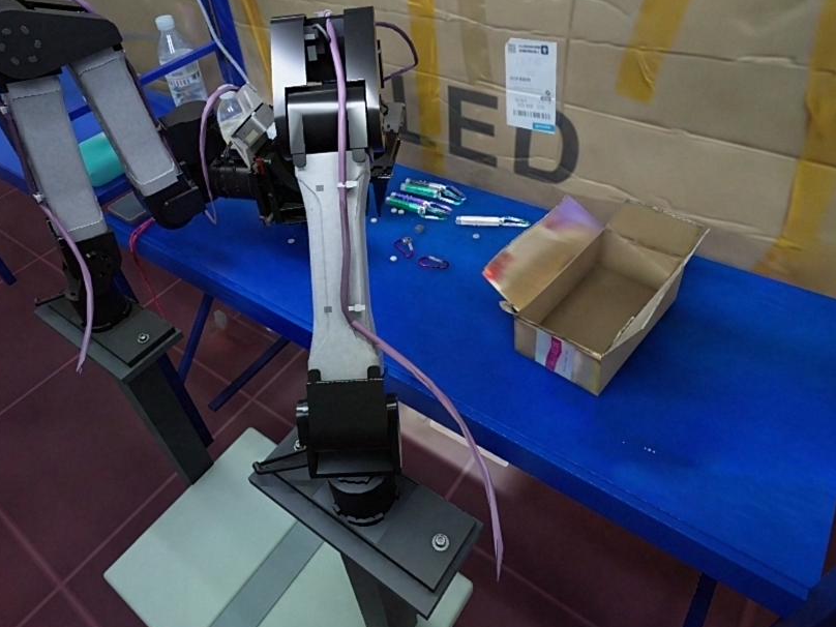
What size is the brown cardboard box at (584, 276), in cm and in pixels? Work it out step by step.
Physical span ≈ 24.1 cm
Edges: (522, 354), (644, 203)
Span in pixels = √((644 − 522)² + (354 − 203)²) = 194 px
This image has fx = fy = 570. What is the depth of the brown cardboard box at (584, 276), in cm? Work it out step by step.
Depth = focal length × physical span / span in pixels = 570 × 24.1 / 194 = 70.8 cm
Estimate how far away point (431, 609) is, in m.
0.496
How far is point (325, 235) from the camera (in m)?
0.489
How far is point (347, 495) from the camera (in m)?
0.511
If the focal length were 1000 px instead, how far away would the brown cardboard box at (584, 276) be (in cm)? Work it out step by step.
Depth = focal length × physical span / span in pixels = 1000 × 24.1 / 194 = 124.2 cm
